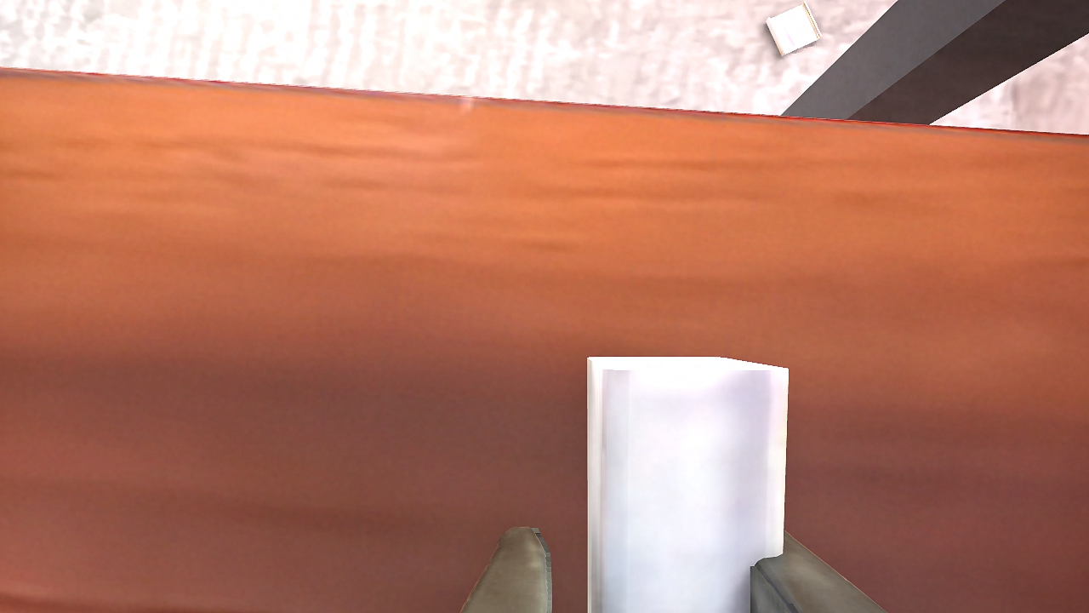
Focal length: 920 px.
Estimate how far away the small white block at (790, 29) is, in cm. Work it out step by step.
True size ≈ 4.9 cm
Endpoints: (773, 37), (814, 19)
Apparent size = √((814 - 773)² + (37 - 19)²) = 45 px
Depth = focal length · true size / apparent size = 920 · 4.9 / 45 = 100.2 cm
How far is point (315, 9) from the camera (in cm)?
106.6
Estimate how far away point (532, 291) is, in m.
0.159
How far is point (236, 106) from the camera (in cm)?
16.0
